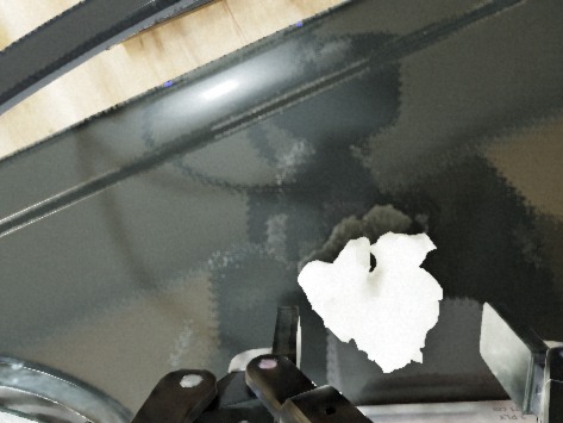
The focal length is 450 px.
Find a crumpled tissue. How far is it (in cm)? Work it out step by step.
Position in the image: (335, 290)
Opposite edges: (360, 237), (388, 371)
Apparent span = sqrt((388 - 360)^2 + (371 - 237)^2) = 137 px
True span ≈ 6.2 cm
Depth = focal length * true span / apparent span = 450 * 6.2 / 137 = 20.4 cm
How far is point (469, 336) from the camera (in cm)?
23.1
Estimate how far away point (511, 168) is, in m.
0.208
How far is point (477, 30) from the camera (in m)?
0.190
